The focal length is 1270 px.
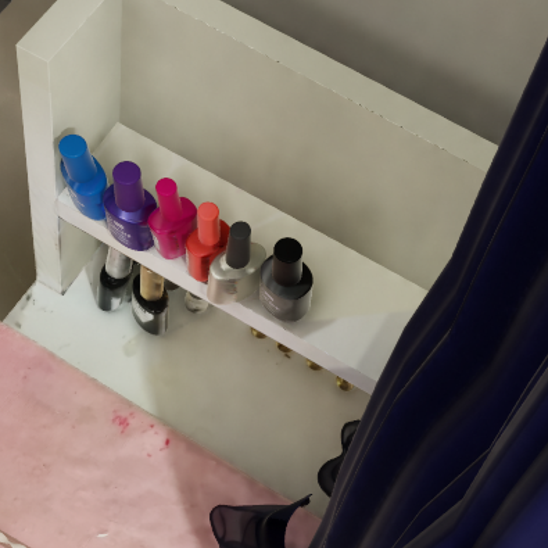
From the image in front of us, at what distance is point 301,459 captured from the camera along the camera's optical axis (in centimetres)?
83.6

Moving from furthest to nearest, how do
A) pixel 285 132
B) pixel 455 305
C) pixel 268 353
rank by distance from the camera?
pixel 268 353, pixel 285 132, pixel 455 305

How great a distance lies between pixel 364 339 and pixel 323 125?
5.21 inches

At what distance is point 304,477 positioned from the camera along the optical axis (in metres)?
0.83

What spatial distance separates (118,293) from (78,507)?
0.15m

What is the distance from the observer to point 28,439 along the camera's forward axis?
817 mm

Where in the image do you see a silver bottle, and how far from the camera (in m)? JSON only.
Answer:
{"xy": [230, 282], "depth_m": 0.722}

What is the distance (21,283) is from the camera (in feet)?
4.09

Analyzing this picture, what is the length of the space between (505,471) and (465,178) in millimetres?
343

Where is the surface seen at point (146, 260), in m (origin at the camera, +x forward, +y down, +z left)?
(0.771, -0.008, 0.078)

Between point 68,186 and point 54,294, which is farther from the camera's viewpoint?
point 54,294

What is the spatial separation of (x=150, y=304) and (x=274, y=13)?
0.704 feet

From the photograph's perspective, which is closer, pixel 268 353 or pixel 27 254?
pixel 268 353

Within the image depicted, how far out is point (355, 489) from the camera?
539mm

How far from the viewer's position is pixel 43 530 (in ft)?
2.59

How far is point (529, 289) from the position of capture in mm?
383

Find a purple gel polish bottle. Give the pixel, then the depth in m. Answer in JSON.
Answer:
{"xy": [131, 224], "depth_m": 0.727}

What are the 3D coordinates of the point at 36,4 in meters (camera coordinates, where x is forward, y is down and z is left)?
(0.864, -0.185, 0.163)

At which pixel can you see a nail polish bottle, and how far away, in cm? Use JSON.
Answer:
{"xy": [106, 290], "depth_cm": 84.7}

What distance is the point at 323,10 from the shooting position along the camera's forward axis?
28.33 inches

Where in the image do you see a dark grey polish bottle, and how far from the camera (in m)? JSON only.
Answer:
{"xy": [296, 298], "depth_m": 0.714}
